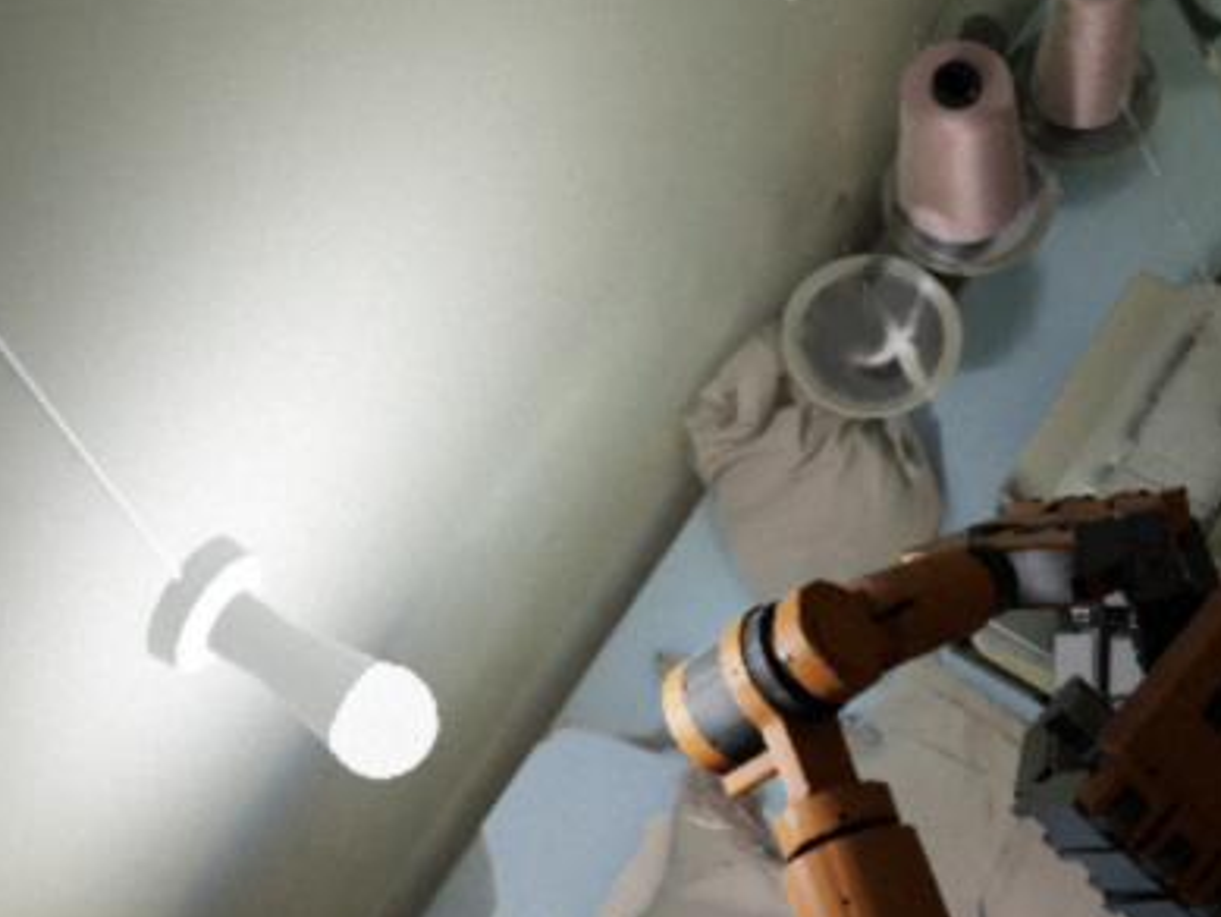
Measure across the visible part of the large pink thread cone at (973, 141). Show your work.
Physical span ~ 8.7 cm
Edge pixels: (900, 141), (1023, 141)
Apparent span = 1023 - 900 = 123 px
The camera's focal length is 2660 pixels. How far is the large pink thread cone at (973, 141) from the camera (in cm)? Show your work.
Distance = focal length * physical span / apparent span = 2660 * 8.7 / 123 = 188.1 cm
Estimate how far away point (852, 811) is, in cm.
132.7
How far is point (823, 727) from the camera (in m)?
1.380
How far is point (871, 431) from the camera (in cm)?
196.6
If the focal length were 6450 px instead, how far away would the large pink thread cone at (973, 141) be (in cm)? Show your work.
Distance = focal length * physical span / apparent span = 6450 * 8.7 / 123 = 456.2 cm
